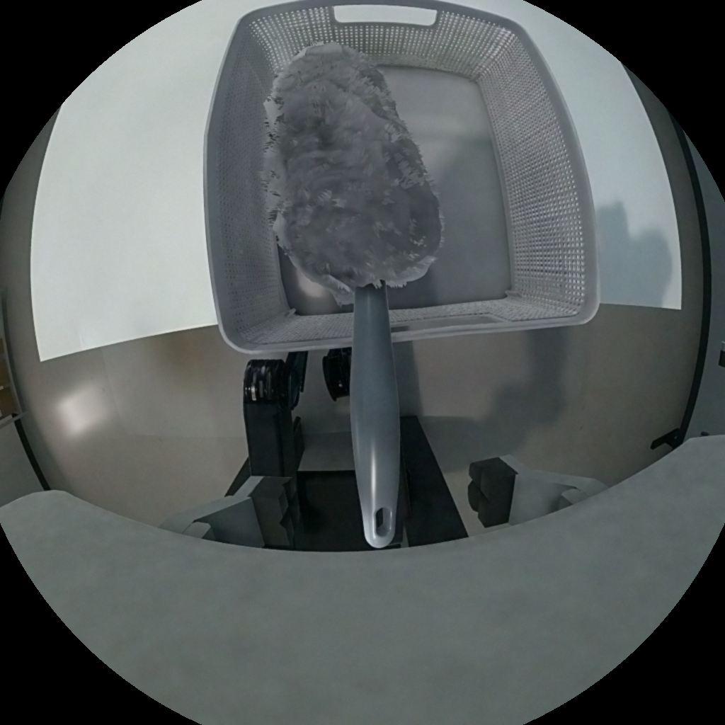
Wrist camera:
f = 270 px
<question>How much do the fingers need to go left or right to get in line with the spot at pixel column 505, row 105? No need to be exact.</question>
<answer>The lateral shift required before the jaws line up with the spot at pixel column 505, row 105 is 0.15m right.</answer>
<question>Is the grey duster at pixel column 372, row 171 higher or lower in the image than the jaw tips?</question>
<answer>The grey duster at pixel column 372, row 171 is higher in the image.</answer>
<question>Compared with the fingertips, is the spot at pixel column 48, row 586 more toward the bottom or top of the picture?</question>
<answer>The spot at pixel column 48, row 586 is nearer the bottom of the picture than the fingertips.</answer>
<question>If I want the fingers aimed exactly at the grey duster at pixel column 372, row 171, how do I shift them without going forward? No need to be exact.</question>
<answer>Before approaching the grey duster, the arm must first move 0.00m left and 0.13m up.</answer>
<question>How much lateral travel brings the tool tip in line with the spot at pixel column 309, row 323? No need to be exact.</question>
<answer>The lateral offset of the spot at pixel column 309, row 323 from the gripper fingertips is 0.05m left.</answer>
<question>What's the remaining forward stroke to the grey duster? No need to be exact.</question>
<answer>Along where the gripper points, the separation between its tips and the grey duster is 0.03m.</answer>
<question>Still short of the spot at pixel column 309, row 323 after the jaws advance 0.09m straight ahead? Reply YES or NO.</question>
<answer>YES</answer>
